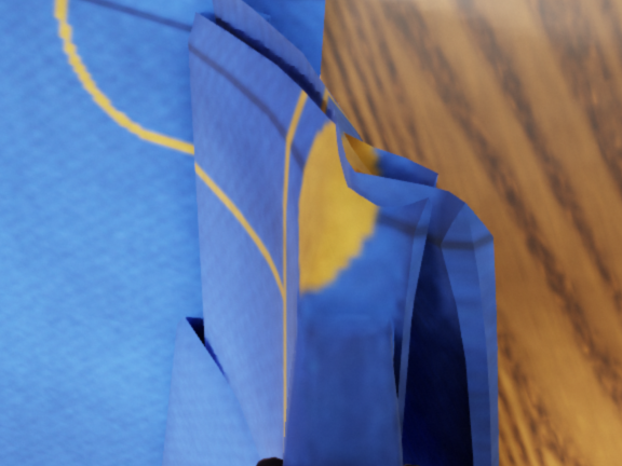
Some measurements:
depth of the spot at (214, 400)
I need it in cm.
It's 17.2 centimeters away.
Give me the depth of the spot at (590, 295). I need it in cm.
It's about 17.2 centimeters away.
Camera-to-spot at (205, 241) range in cm?
Estimated at 16.5 centimeters.
Identify the one closer to the camera: the spot at (43, 313) or the spot at (354, 301).
The closer one is the spot at (354, 301).
Is the spot at (17, 321) nearer the camera than the spot at (172, 1) is?
No.
